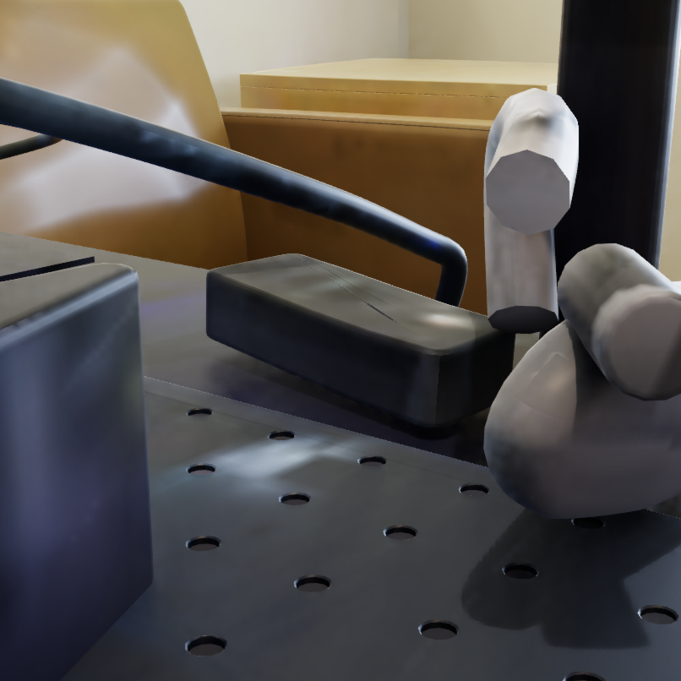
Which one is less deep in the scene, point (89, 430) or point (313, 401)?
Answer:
point (89, 430)
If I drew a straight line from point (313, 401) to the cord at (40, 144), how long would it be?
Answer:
22.3 cm
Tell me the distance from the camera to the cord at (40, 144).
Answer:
49.2 cm
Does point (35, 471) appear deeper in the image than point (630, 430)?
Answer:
nope
